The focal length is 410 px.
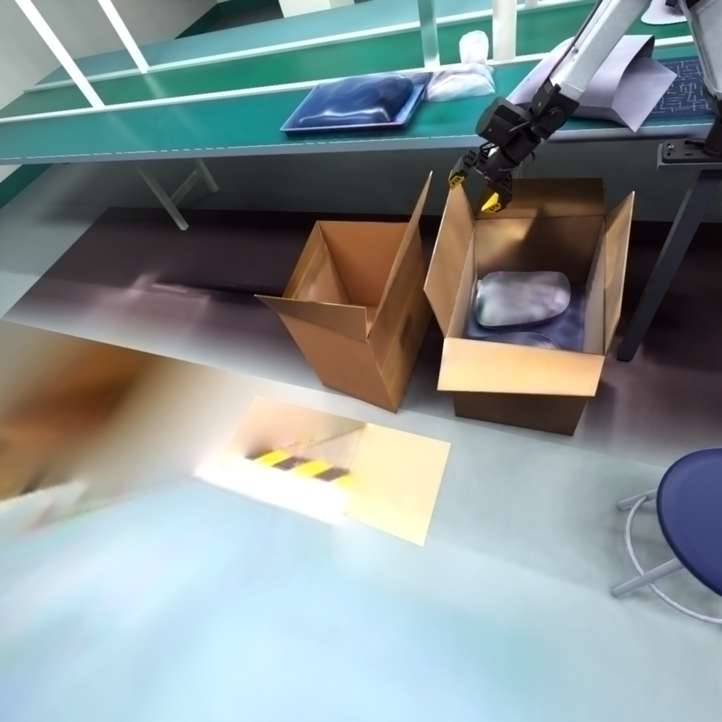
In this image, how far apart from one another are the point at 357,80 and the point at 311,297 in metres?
0.747

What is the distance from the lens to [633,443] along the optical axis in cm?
129.9

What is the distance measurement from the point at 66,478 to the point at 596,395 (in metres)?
2.155

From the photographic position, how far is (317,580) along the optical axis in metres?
1.305

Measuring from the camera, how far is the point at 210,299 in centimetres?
222.8

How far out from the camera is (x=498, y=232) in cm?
137.5

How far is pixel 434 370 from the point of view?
1.629 meters

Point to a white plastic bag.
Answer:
(474, 42)

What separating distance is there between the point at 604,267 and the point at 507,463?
66.5 cm

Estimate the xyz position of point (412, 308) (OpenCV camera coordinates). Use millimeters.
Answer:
(190, -192, 1518)

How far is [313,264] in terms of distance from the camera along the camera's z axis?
155.4 cm

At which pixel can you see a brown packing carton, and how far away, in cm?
[578, 226], 127.9 cm

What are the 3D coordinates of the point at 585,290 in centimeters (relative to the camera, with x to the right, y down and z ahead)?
(78.6, -24.6, 144.4)

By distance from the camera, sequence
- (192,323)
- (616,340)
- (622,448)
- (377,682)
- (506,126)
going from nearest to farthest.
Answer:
(506,126), (377,682), (622,448), (616,340), (192,323)

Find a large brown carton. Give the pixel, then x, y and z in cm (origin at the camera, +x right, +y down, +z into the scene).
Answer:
(381, 328), at (6.2, -10.0, 126.9)

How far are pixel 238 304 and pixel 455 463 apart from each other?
1372mm

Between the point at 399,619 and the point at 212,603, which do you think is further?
the point at 212,603

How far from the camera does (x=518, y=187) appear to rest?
1255 mm

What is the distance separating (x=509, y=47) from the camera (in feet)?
4.211

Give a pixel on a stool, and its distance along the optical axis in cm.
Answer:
[695, 531], 76.6 cm

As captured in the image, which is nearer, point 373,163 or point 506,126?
point 506,126
